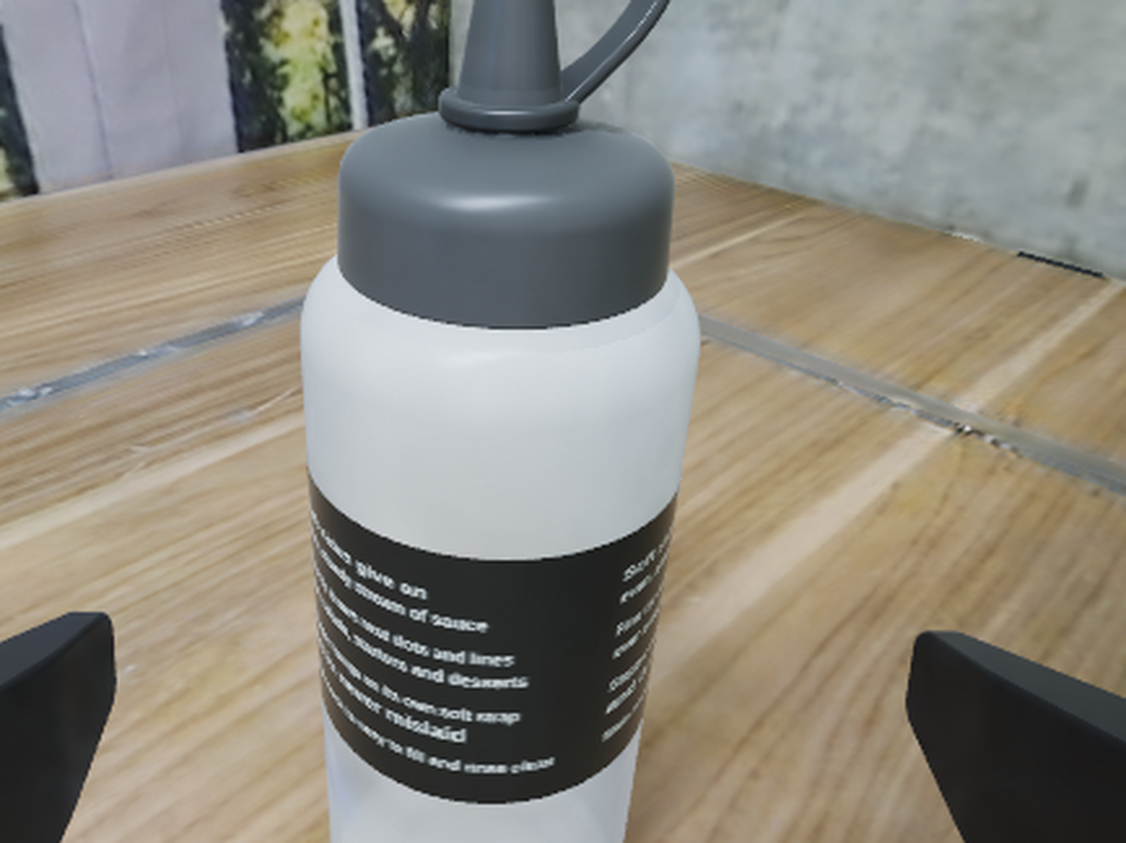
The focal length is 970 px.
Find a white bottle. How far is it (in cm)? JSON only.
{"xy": [468, 431], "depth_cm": 12.4}
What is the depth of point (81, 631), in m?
0.097
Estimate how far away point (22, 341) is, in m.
0.439
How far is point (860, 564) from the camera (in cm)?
31.1
